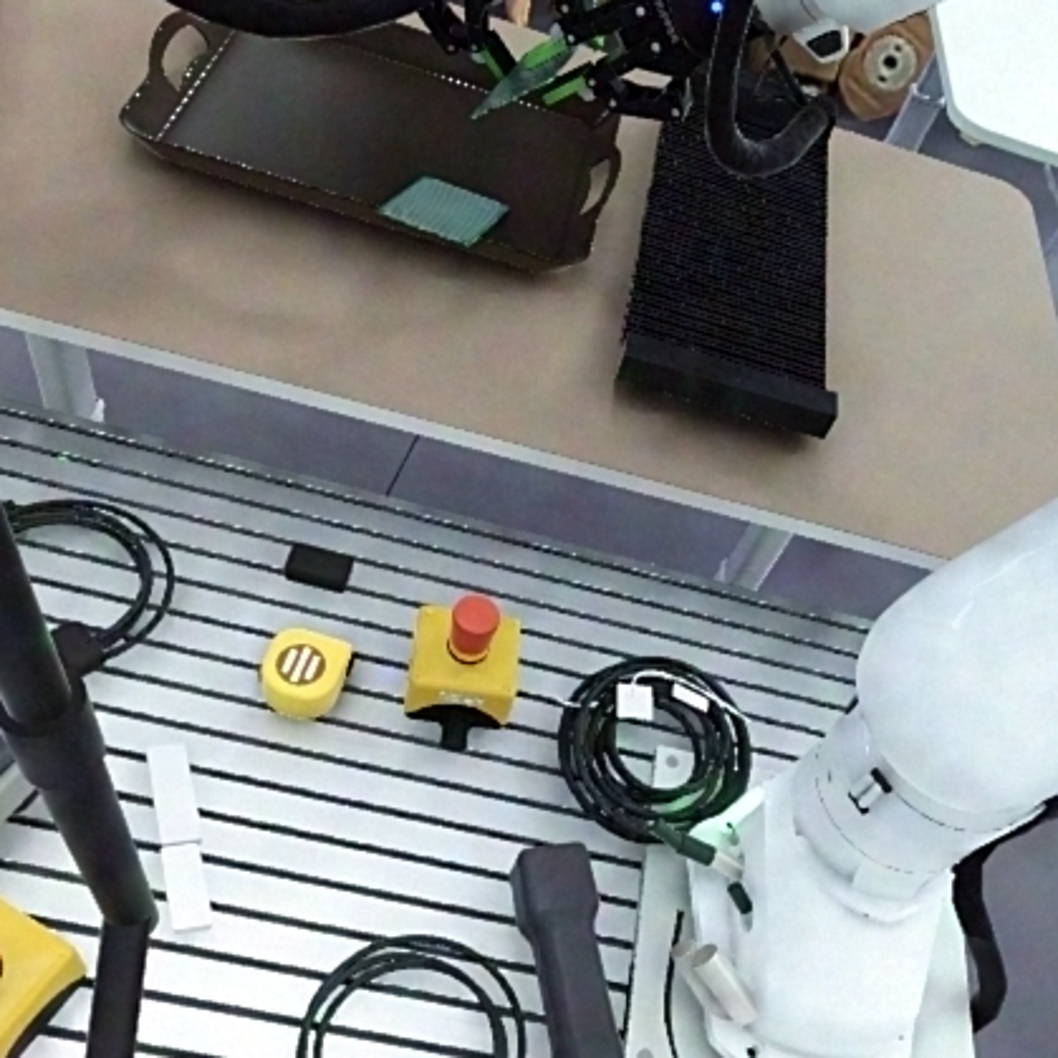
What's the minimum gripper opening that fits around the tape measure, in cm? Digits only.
5.9

